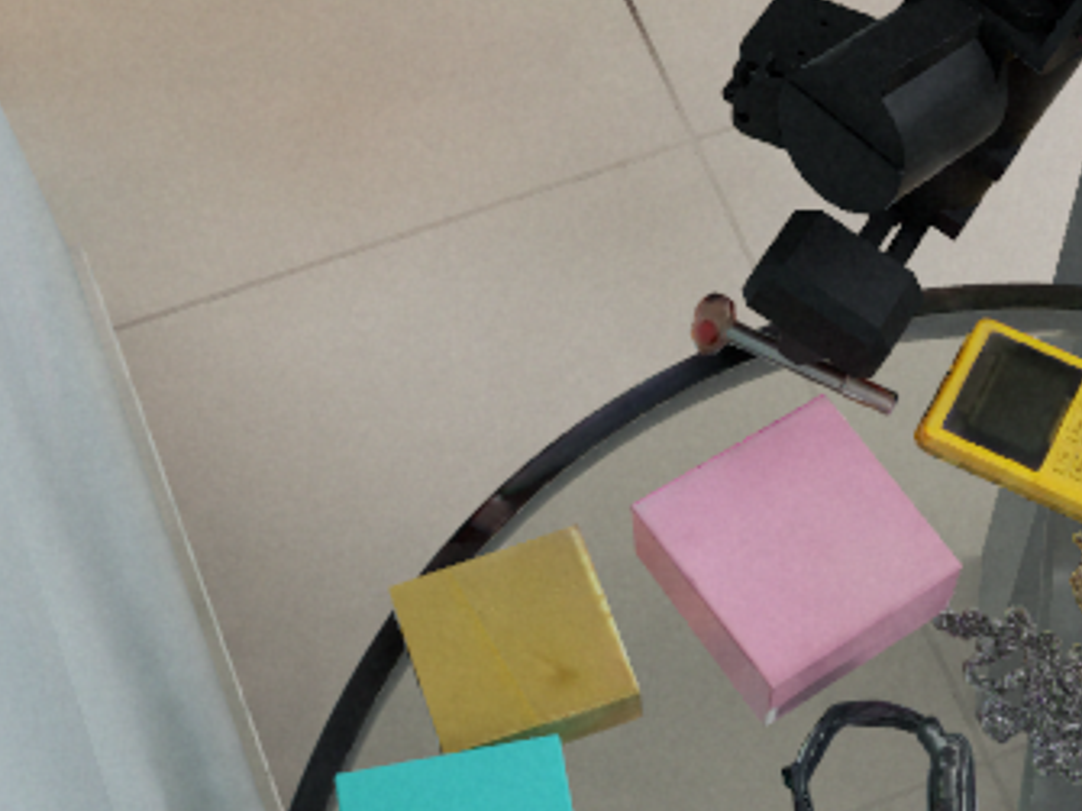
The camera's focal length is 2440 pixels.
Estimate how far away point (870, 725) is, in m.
1.03
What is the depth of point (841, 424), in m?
1.04
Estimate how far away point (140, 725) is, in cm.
109.1
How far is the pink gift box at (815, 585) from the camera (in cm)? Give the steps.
Actual size ≈ 10.8 cm
Endpoints: (725, 449), (867, 662)
Apparent size = √((867 - 725)² + (662 - 449)²) = 256 px
Distance = focal length × actual size / apparent size = 2440 × 10.8 / 256 = 102.9 cm
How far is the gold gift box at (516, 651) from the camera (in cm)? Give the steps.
Actual size ≈ 8.2 cm
Endpoints: (420, 684), (613, 620)
Apparent size = √((613 - 420)² + (684 - 620)²) = 203 px
Distance = focal length × actual size / apparent size = 2440 × 8.2 / 203 = 98.6 cm
